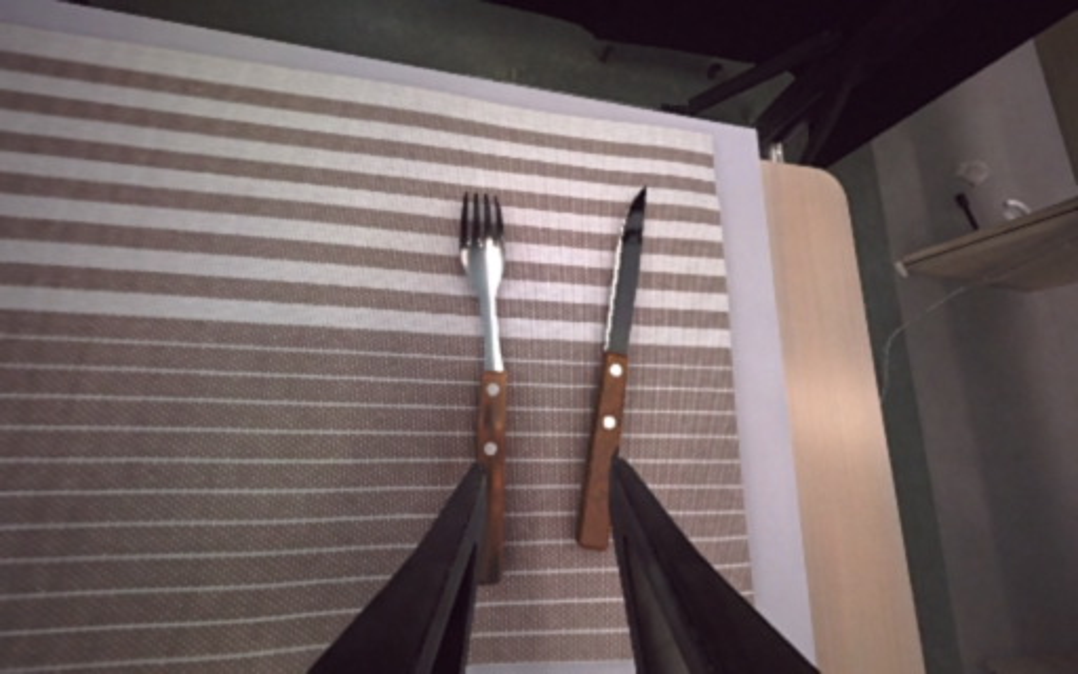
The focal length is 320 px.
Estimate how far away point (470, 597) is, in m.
0.08
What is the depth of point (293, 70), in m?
0.18
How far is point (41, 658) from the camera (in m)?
0.12
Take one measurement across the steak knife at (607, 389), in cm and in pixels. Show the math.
Real span ≈ 19.0 cm
Edge pixels: (590, 549), (629, 202)
Span in the image = √((629 - 590)² + (549 - 202)²) = 349 px
